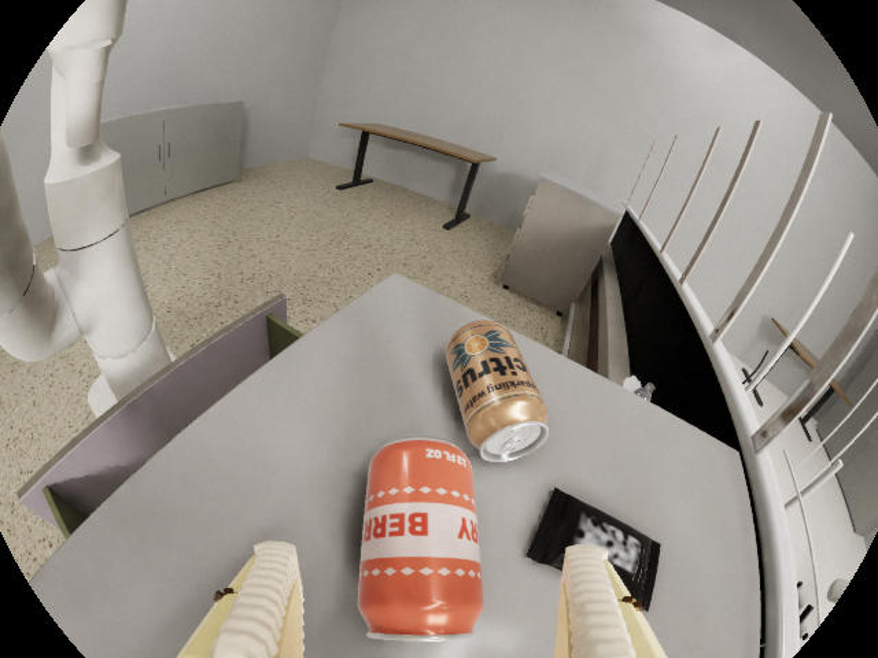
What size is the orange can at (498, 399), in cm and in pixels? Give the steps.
Physical size ≈ 12.2 cm
Endpoints: (473, 321), (518, 457)
Size in the image = √((518 − 473)² + (457 − 321)²) = 143 px
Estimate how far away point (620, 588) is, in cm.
6.4
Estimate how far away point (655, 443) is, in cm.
31.2
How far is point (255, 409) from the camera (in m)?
0.229
